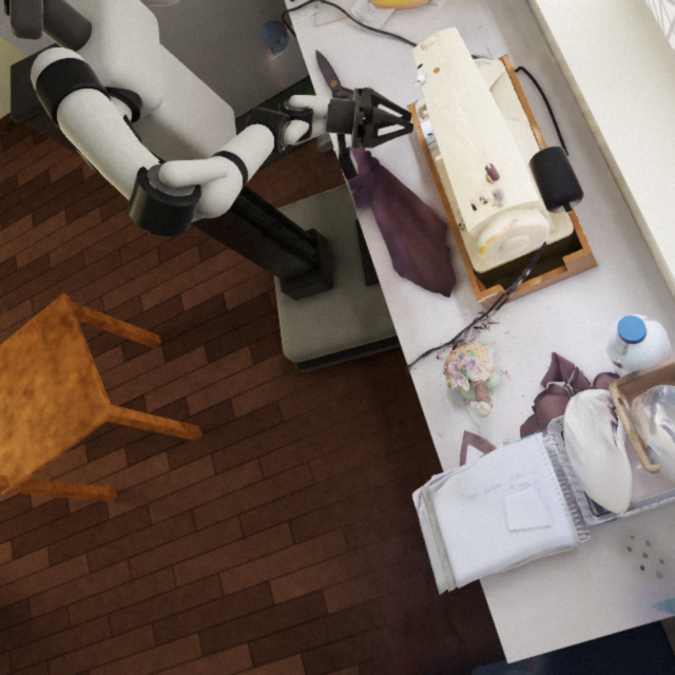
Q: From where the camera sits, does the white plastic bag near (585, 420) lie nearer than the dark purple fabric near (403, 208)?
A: yes
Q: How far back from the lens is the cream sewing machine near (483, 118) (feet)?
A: 3.9
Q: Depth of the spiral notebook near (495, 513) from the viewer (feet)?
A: 4.2
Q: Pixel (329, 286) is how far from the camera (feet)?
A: 7.2
